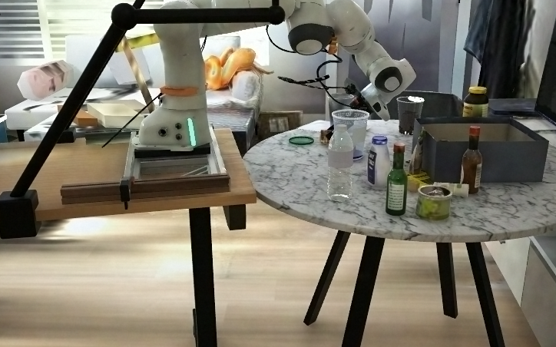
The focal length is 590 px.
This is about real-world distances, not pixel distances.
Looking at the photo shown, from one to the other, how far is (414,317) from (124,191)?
1446mm

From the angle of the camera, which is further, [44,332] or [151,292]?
[151,292]

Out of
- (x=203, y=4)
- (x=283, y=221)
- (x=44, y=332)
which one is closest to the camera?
(x=203, y=4)

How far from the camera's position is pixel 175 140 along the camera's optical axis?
5.302ft

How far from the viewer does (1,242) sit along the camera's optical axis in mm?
3023

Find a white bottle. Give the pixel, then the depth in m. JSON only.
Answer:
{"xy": [378, 156], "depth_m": 1.586}

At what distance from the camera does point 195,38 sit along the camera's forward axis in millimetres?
1525

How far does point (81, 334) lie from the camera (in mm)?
2266

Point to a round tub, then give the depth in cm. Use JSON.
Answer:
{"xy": [435, 204], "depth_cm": 139.6}

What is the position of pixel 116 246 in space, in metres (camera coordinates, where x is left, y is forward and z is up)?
(0.810, 2.977, -0.364)

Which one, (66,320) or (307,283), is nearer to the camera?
(66,320)

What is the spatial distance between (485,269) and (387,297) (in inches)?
30.20

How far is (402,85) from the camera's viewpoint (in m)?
1.908

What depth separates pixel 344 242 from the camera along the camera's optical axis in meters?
2.103

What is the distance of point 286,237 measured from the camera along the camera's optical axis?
3049mm

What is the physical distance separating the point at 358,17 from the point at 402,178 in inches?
18.40

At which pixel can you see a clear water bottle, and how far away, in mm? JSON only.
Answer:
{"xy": [336, 186], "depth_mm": 1516}

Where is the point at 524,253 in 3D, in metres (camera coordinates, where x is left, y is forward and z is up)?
(-0.910, 2.189, -0.296)

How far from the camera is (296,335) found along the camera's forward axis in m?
2.248

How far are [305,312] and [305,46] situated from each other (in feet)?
4.054
